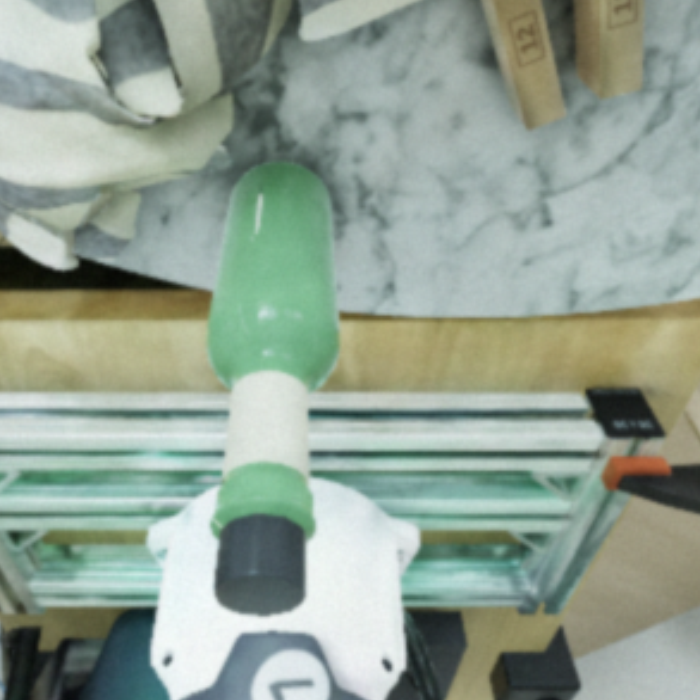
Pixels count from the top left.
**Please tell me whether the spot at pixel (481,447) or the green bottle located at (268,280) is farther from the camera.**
the spot at pixel (481,447)

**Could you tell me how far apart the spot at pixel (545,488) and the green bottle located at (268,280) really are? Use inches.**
approximately 13.4 in

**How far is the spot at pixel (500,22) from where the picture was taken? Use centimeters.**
approximately 19.9 cm

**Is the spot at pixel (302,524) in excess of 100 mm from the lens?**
yes

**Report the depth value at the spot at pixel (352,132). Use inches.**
approximately 10.0 in

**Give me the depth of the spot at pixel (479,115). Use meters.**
approximately 0.252 m

